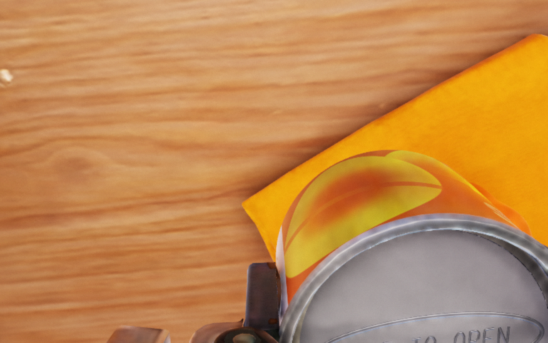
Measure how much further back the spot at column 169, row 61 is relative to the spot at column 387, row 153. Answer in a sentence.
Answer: It's 0.111 m deeper.
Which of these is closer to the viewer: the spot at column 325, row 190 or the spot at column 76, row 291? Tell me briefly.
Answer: Closer: the spot at column 325, row 190
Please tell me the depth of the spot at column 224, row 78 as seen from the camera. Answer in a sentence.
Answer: That's 0.284 m.
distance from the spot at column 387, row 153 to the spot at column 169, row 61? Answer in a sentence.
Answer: It's about 0.142 m.
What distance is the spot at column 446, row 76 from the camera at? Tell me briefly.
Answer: 0.286 m from the camera.
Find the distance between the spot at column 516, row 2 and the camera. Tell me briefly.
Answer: Roughly 0.278 m.
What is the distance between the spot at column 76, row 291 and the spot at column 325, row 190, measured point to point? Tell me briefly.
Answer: Roughly 0.192 m in a straight line.
